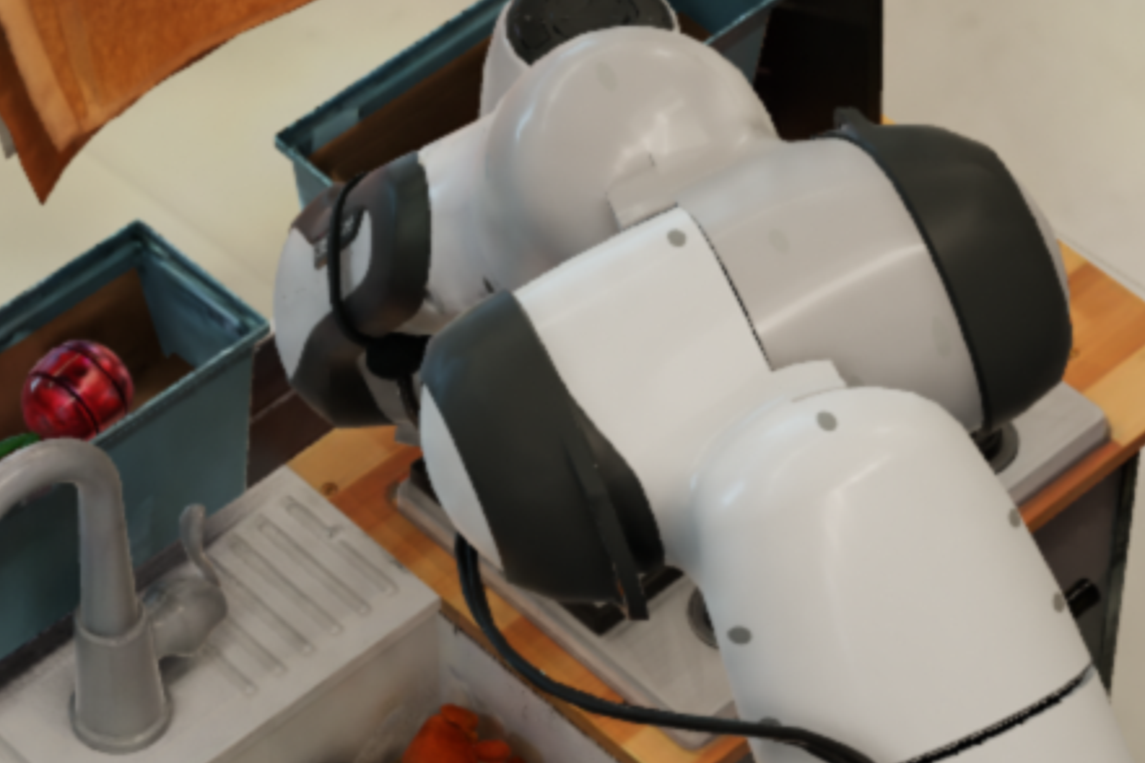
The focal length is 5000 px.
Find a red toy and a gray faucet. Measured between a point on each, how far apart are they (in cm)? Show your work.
Red toy: pixel (89, 390), depth ~ 233.2 cm
Gray faucet: pixel (112, 714), depth ~ 237.6 cm
Gap across the image ~ 15.6 cm
Depth gap = 237.6 - 233.2 = 4.4 cm
Distance = sqrt(gap across the image**2 + depth gap**2) = sqrt(15.6**2 + 4.4**2) = 16.2 cm
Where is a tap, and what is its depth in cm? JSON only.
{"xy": [105, 554], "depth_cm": 230.4}
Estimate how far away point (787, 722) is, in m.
1.539
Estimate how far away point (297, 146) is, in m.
2.446
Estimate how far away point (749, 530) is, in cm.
153.8
